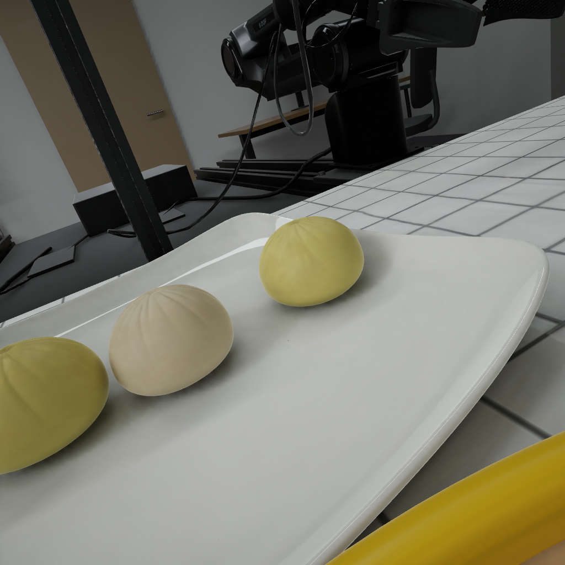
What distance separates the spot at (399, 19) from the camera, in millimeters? Approx. 318 millimetres.
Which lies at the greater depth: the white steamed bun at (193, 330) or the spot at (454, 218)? The spot at (454, 218).
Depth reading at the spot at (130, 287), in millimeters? Approx. 271 millimetres.
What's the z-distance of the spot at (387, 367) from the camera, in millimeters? Approx. 139 millimetres.
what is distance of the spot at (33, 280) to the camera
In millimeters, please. Approx. 598 millimetres.
